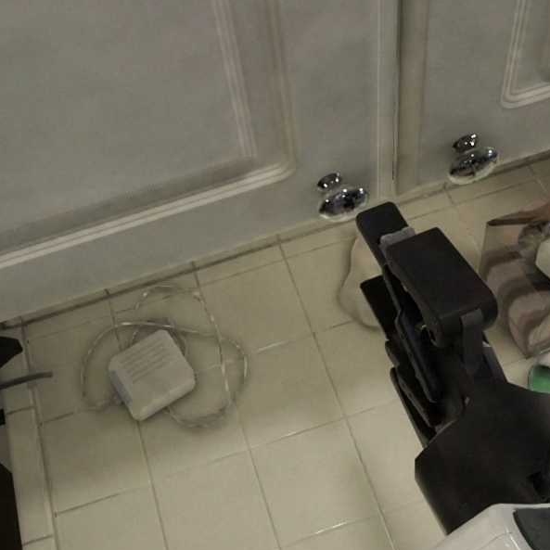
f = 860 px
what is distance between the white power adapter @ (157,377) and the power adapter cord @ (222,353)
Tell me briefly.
Roughly 9.8 cm.
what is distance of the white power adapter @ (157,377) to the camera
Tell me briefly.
It's about 96.8 cm away.
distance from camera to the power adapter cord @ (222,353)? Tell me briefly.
Approximately 91.6 cm.
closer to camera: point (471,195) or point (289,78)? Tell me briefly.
Point (289,78) is closer to the camera.
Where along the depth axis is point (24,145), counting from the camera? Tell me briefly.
Roughly 40.1 cm.
